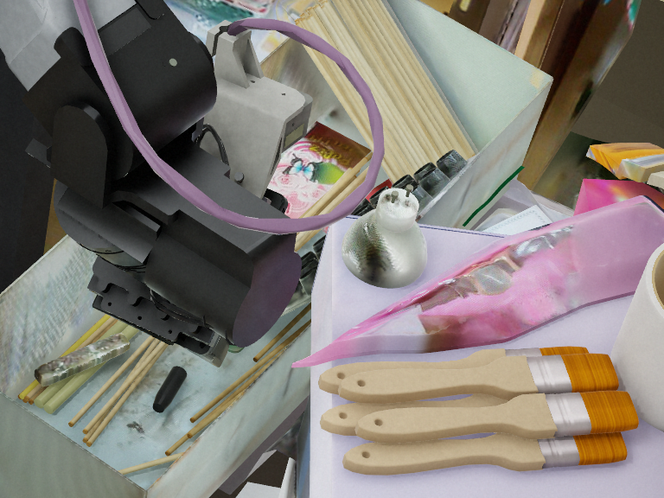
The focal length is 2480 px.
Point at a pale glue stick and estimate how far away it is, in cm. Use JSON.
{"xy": [73, 386], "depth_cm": 147.8}
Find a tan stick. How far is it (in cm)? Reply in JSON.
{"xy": [107, 385], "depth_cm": 148.5}
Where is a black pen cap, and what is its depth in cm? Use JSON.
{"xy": [169, 396], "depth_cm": 147.6}
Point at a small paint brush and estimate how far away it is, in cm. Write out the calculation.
Position in the image: (533, 412)
Edges: (354, 429), (635, 409)
Size in the image = √((635 − 354)² + (429 − 409)²) = 282 px
True size ≈ 15.3 cm
Depth = focal length × true size ÷ size in the image = 2480 × 15.3 ÷ 282 = 134.6 cm
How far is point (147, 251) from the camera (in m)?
1.260
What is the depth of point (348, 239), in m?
1.352
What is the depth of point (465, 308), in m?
1.333
